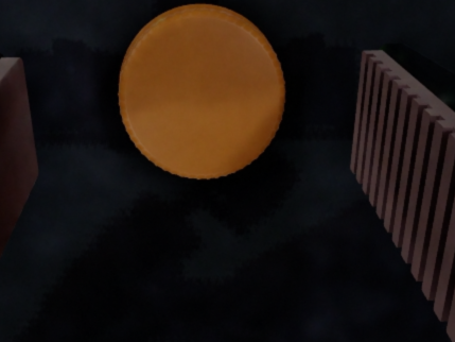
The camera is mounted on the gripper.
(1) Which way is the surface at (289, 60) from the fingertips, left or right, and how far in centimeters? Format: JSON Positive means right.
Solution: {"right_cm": 2.0}
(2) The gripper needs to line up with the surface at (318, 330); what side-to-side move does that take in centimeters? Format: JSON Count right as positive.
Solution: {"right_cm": 2.9}
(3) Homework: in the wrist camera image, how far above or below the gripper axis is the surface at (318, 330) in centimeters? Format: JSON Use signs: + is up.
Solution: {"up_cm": -5.9}
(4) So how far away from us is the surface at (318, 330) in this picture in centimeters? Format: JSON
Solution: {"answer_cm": 15.1}
